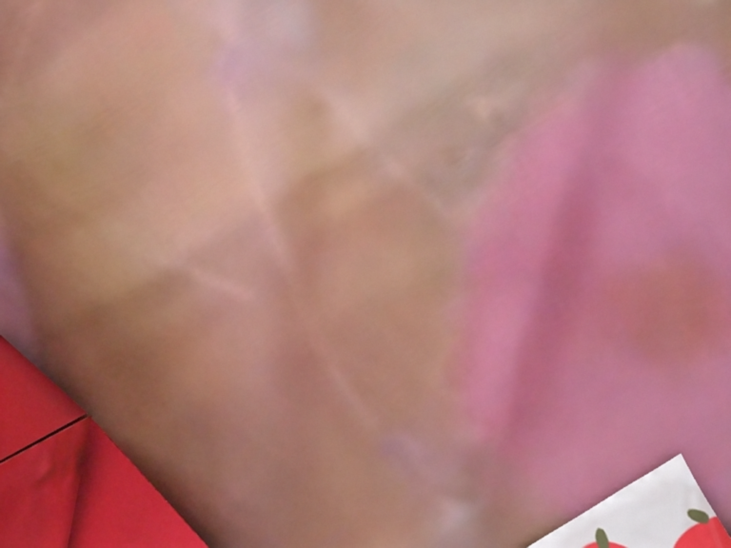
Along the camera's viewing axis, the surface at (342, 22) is 167 millimetres out.
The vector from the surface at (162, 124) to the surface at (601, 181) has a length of 91 millimetres.
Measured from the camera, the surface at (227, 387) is 173 millimetres away.
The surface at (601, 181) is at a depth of 164 millimetres.
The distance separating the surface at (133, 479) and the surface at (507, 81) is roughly 113 millimetres.
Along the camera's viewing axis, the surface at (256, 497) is 173 millimetres out.
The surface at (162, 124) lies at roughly 171 millimetres from the camera.
